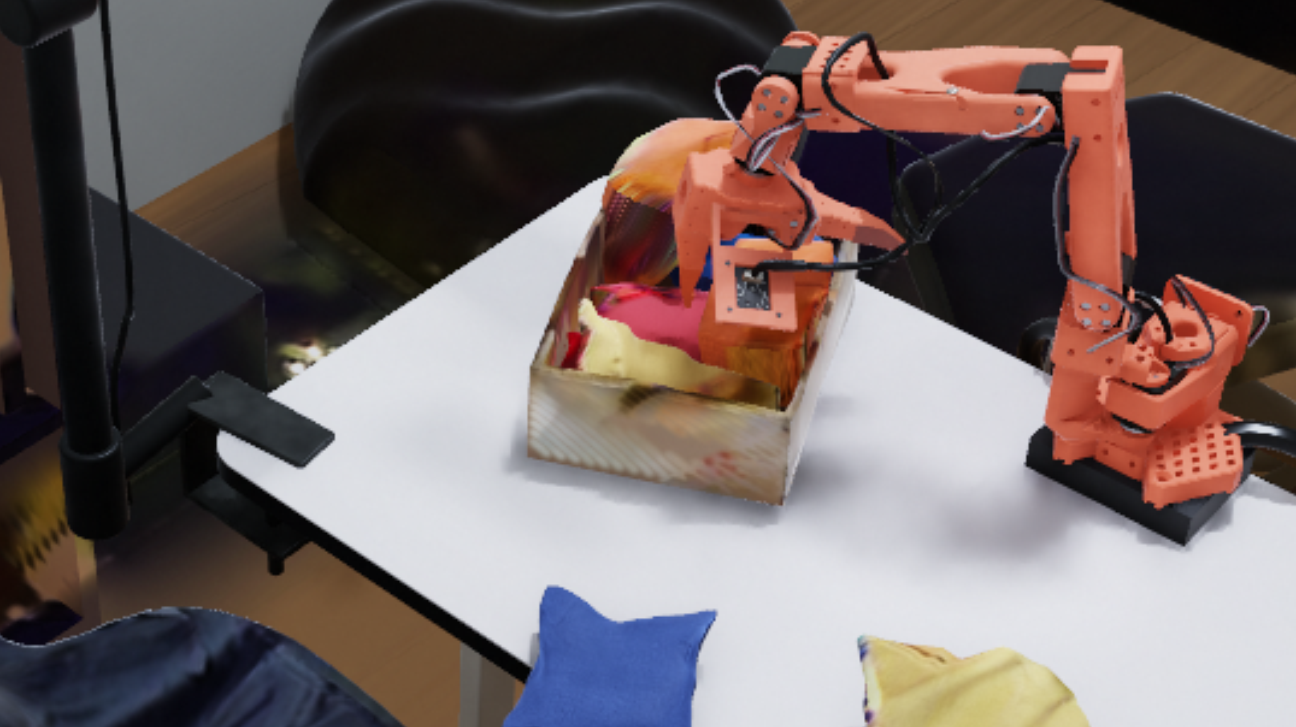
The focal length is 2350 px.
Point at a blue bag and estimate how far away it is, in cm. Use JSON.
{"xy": [644, 665], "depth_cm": 118.9}
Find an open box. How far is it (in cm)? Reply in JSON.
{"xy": [764, 444], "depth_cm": 129.7}
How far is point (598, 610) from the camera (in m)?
1.26
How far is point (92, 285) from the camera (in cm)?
129.0
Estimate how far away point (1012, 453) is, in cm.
135.9
